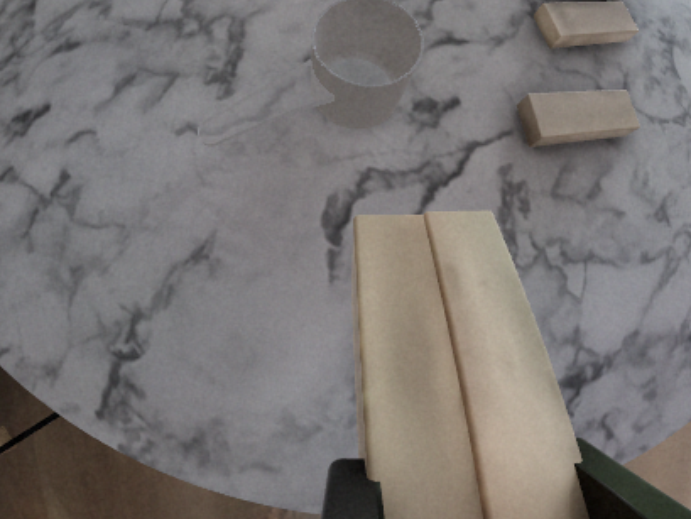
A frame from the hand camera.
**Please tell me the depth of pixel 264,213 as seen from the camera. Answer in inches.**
7.8

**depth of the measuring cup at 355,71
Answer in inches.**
8.2

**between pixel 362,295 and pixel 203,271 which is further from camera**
pixel 203,271

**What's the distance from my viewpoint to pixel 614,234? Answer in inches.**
8.5

